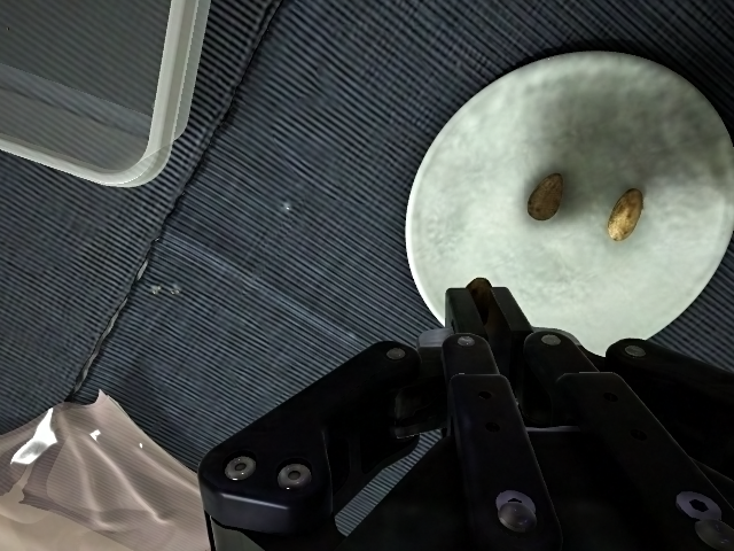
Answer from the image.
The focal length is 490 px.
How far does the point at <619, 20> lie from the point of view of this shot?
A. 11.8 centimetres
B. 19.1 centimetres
B
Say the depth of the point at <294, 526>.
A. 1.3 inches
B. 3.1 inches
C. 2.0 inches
B
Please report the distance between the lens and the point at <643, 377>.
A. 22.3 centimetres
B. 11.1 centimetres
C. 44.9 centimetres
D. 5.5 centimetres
B
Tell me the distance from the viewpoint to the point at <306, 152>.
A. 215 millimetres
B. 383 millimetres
A
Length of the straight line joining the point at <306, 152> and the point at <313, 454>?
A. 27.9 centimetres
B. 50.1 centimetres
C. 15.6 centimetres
C
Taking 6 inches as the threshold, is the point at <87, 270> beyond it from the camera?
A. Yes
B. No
A
